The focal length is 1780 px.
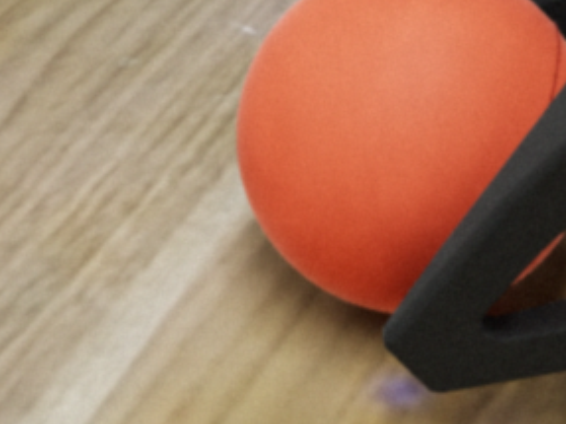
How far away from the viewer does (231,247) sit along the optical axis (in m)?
0.333

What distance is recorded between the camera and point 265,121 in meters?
0.291

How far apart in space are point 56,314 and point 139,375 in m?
0.023

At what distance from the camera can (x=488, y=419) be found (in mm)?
292

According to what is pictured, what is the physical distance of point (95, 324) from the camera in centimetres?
31.3

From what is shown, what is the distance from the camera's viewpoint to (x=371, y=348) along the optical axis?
308mm

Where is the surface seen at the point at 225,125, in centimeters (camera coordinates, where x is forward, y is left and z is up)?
(37.2, 1.2, 1.8)

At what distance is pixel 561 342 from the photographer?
0.270m

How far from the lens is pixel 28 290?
0.321m

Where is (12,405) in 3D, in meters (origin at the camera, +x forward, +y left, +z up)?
(0.294, 0.044, -0.031)

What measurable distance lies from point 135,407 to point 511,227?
74 mm

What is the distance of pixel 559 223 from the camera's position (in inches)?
10.00

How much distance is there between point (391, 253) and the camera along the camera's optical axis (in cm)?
28.5

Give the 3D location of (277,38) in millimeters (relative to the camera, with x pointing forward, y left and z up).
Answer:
(296, 1, 29)
